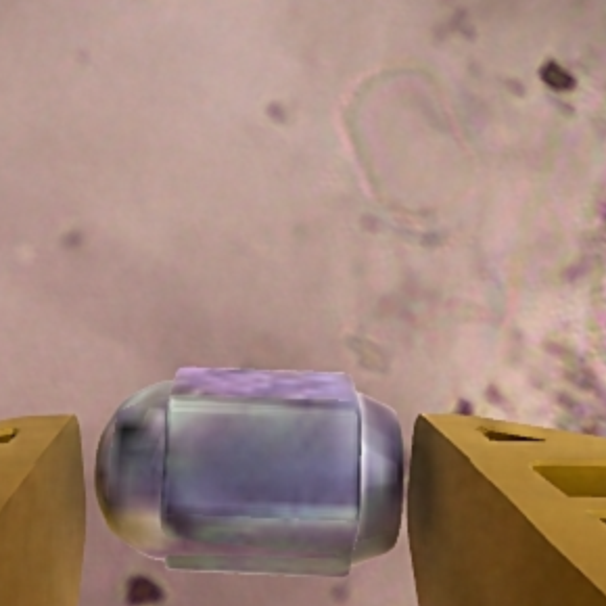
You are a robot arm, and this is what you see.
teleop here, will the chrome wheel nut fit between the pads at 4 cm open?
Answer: yes
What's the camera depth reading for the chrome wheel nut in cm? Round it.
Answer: 8 cm
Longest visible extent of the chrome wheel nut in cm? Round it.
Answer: 3 cm
